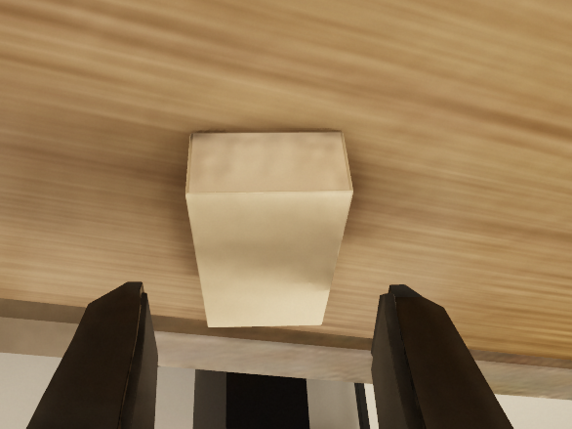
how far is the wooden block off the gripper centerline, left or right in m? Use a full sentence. Measured sideways from the fingers, the position of the wooden block is 0.004 m left.
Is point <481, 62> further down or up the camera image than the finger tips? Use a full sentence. In the camera image, point <481, 62> appears further up.
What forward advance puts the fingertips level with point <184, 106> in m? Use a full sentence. The gripper's remaining advance to be level with point <184, 106> is 0.012 m.
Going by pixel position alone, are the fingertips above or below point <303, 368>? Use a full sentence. In the photo, the fingertips are above point <303, 368>.
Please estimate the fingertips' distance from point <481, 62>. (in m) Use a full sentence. Point <481, 62> sits 0.065 m from the gripper's fingertips.
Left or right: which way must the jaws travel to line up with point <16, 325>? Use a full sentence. Point <16, 325> lies to the gripper's left.
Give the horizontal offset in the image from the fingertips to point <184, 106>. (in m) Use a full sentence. Taken left-right from the claw, point <184, 106> is located 0.015 m left.
